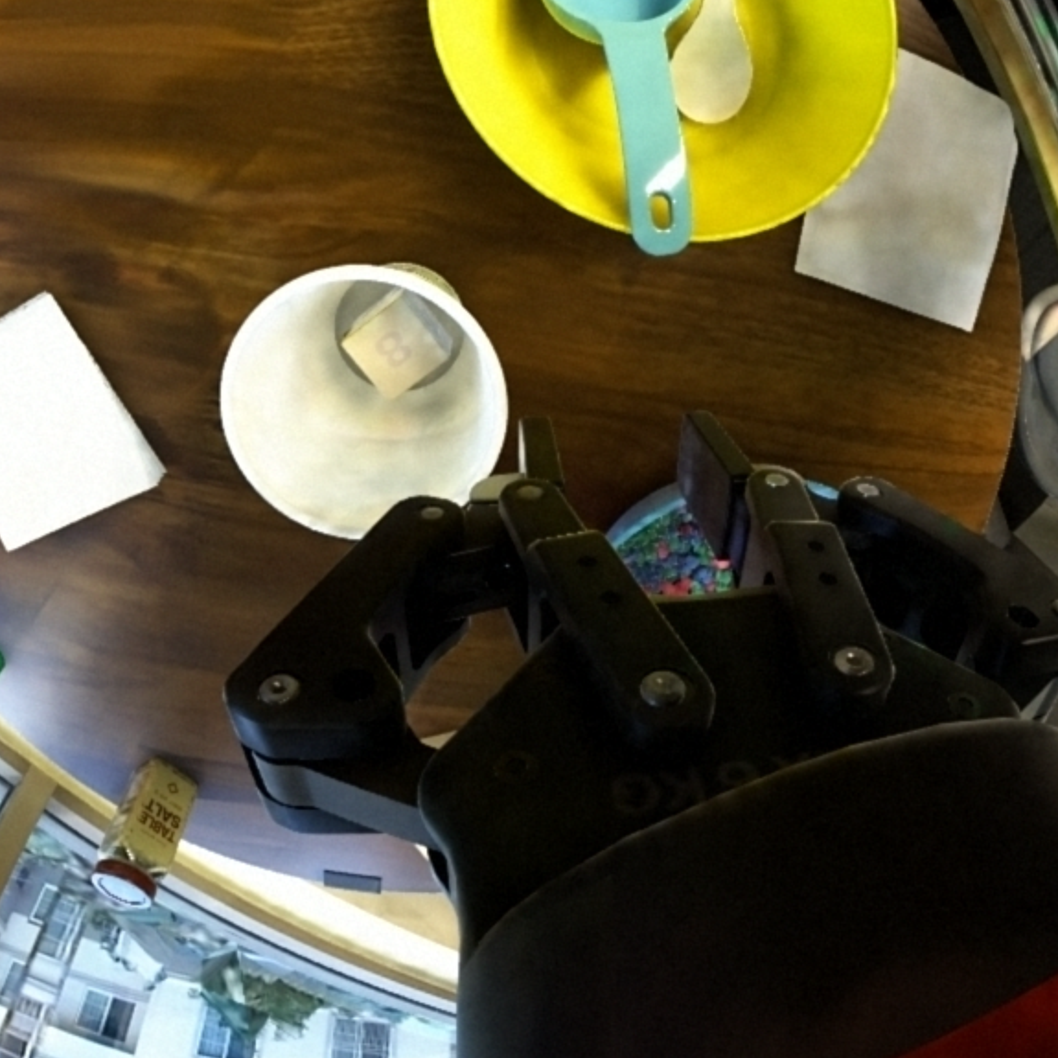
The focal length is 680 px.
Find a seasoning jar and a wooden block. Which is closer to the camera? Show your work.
Seasoning jar: at (164, 793), depth ≈ 39.9 cm
Wooden block: at (389, 332), depth ≈ 24.4 cm
Compare the depths: 24.4 < 39.9
Answer: wooden block
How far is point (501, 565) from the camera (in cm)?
12.6
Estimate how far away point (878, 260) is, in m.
0.292
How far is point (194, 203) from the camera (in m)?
0.281
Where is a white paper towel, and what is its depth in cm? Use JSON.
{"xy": [63, 462], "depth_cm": 32.1}
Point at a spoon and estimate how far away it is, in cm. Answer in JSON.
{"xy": [724, 83], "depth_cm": 25.6}
